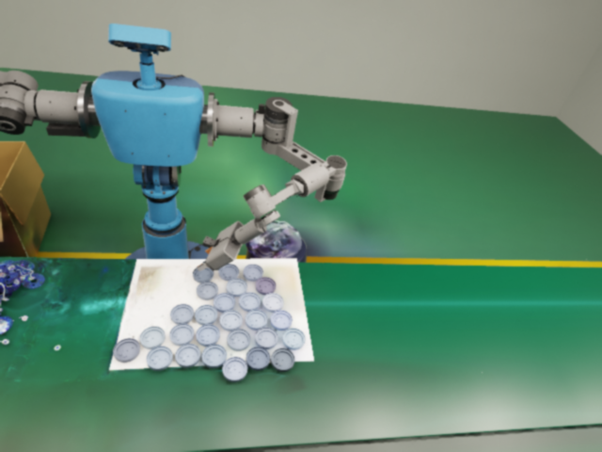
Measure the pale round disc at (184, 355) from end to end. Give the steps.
Physical size ≈ 6.4 cm
Edges: (174, 355), (200, 355)
Apparent size = 200 - 174 = 26 px
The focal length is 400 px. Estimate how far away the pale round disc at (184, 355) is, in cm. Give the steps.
Distance from the camera = focal length · physical size / apparent size = 400 · 6.4 / 26 = 98.5 cm
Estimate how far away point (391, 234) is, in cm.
269.9
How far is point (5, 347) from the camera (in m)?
1.01
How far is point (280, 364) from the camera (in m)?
1.07
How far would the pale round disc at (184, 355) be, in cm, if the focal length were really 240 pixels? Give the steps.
Distance from the camera = focal length · physical size / apparent size = 240 · 6.4 / 26 = 59.1 cm
